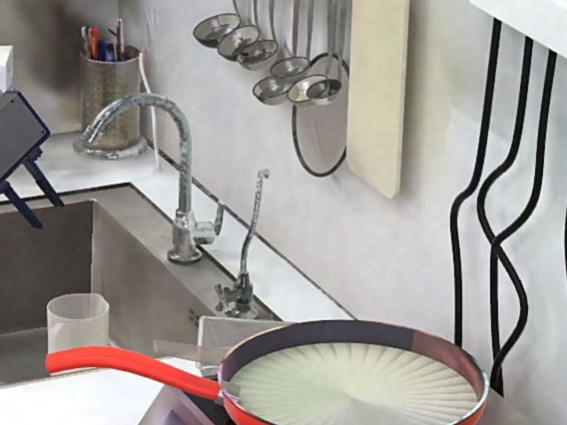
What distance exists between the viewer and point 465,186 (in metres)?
3.128

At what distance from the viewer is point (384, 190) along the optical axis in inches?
128.60

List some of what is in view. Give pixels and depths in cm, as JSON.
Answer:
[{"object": "red frying pan", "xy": [406, 394], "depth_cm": 298.0}, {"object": "steel tap", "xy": [188, 224], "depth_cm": 362.2}, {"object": "hanging cutting board", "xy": [372, 78], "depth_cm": 325.1}]

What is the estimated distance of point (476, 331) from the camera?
10.356 feet

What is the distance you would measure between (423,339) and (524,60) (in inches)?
15.63

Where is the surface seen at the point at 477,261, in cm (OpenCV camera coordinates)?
(24.5, 6.2, 312.8)

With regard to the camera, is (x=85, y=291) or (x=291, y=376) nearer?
(x=291, y=376)

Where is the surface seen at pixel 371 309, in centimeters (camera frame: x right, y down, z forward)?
(12.2, 13.5, 342.1)

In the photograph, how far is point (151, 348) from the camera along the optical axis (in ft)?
12.200

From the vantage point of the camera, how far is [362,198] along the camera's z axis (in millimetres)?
3396

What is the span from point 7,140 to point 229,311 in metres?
0.466

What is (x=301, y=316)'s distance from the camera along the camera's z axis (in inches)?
136.80

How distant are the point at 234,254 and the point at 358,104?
0.456m

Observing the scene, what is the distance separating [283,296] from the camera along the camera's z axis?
3535mm

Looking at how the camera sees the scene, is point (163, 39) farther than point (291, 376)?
Yes

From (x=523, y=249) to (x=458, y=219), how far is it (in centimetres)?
15.9

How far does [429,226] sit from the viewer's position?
127.21 inches

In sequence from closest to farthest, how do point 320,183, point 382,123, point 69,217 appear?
point 382,123 < point 320,183 < point 69,217
